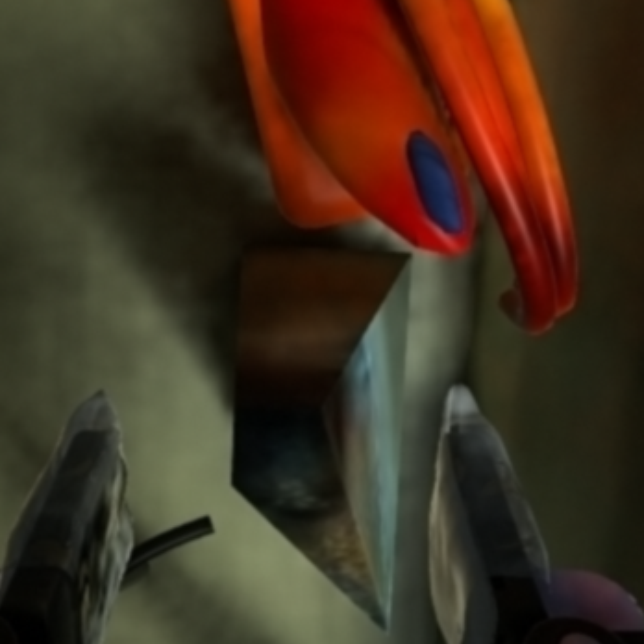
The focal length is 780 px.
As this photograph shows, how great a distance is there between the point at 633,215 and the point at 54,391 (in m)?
0.217

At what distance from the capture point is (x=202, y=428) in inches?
12.11

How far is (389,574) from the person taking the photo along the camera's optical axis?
0.204 m

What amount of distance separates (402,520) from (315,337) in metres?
0.169

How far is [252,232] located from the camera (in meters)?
0.288

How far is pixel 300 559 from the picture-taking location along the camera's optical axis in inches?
12.86

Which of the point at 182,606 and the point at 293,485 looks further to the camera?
the point at 182,606

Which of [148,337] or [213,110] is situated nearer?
[213,110]

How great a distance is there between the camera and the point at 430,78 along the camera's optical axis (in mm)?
143

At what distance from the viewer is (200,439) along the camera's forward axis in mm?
309

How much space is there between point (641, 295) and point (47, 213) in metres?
0.204

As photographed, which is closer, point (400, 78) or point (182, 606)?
point (400, 78)

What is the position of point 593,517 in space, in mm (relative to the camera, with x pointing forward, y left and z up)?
(196, -66, -48)

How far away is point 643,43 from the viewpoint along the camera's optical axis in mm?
178

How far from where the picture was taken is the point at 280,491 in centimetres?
15.1

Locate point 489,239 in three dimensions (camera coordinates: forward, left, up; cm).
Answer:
(28.7, -6.1, 3.0)

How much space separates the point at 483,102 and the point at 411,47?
20mm

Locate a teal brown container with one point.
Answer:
[334, 411]
